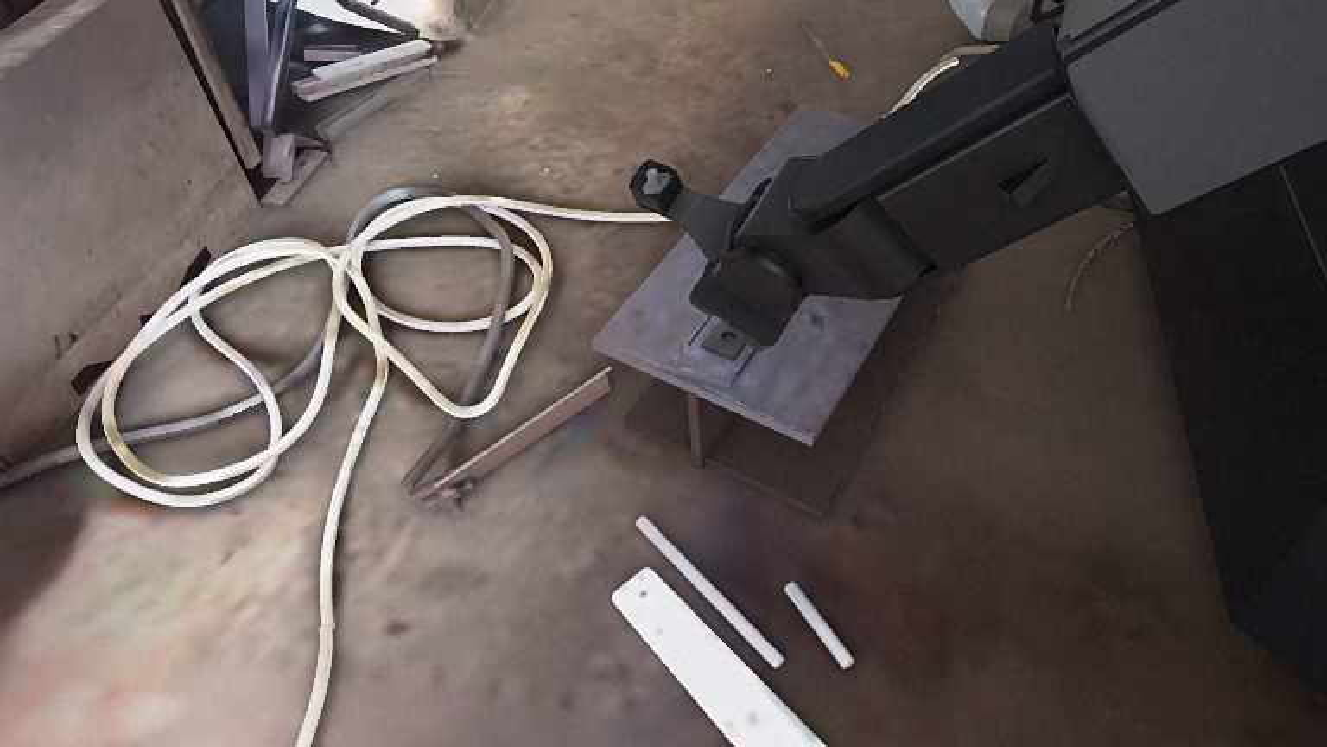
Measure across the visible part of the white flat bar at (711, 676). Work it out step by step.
Actual span ≈ 4.3 cm
Endpoints: (692, 695), (735, 654)
Span in the image = √((735 - 692)² + (695 - 654)²) = 59 px
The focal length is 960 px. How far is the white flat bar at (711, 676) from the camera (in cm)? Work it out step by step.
Depth = focal length × actual span / span in the image = 960 × 4.3 / 59 = 70.0 cm
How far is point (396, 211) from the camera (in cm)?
103.6
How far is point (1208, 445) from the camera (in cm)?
70.8
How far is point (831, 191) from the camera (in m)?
0.483
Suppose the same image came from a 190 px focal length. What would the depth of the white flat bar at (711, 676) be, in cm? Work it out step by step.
Depth = focal length × actual span / span in the image = 190 × 4.3 / 59 = 13.8 cm
